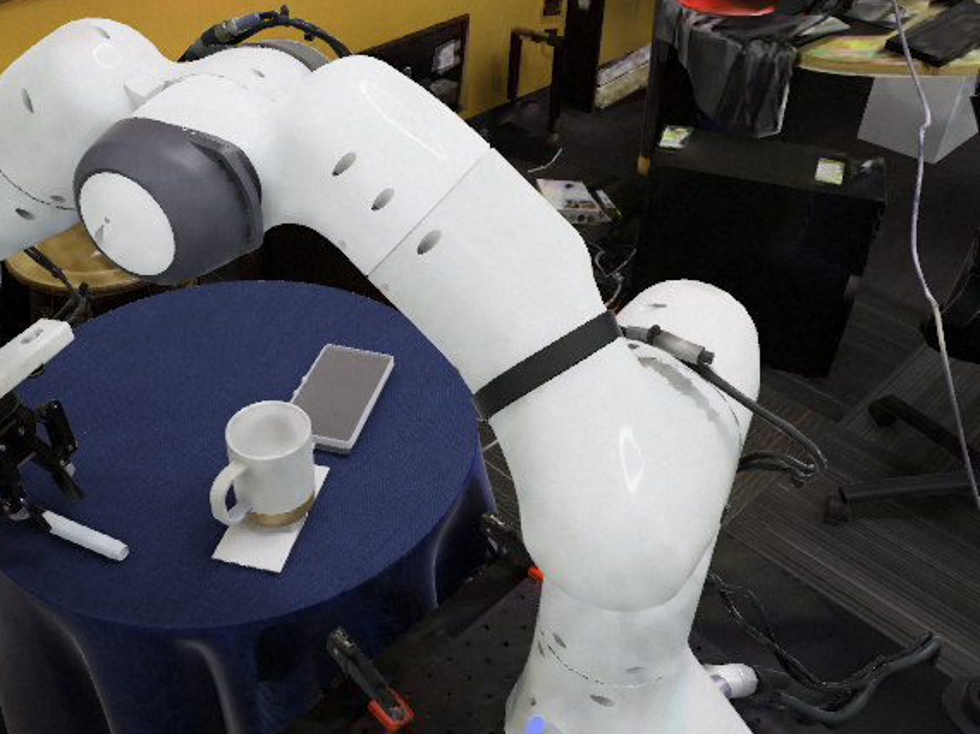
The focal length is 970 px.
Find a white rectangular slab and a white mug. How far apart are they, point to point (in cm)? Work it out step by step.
White rectangular slab: pixel (243, 545), depth ≈ 102.0 cm
White mug: pixel (272, 452), depth ≈ 107.2 cm
Offset across the image ≈ 9.3 cm
Depth offset = 107.2 - 102.0 = 5.2 cm
Straight-line distance = √(offset across the image² + depth offset²) = √(9.3² + 5.2²) = 10.7 cm
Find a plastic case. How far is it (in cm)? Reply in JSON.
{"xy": [356, 391], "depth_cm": 119.4}
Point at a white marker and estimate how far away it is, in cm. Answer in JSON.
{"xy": [54, 519], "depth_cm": 103.1}
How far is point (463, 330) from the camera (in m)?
0.557
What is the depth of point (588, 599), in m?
0.531
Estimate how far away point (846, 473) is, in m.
2.161
